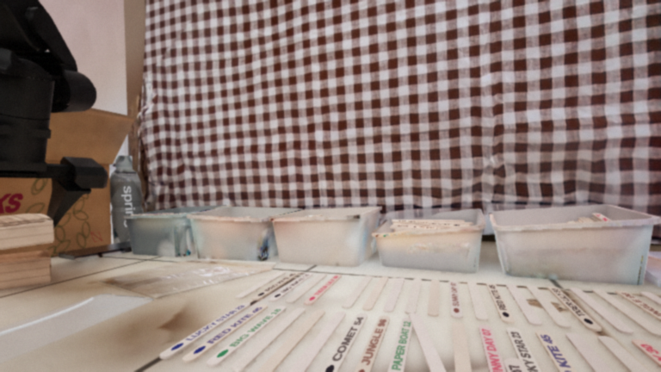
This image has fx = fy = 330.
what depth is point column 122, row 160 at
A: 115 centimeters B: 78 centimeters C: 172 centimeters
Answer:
B
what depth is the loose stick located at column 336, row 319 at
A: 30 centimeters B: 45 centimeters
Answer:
A
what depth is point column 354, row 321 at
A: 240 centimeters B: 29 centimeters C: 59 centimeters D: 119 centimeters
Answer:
B
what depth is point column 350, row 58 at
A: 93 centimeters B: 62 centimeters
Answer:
B
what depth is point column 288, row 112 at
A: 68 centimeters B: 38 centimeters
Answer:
A
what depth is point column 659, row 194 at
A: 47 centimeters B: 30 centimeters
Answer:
A
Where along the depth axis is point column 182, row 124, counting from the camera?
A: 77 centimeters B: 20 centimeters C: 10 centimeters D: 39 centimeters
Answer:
A
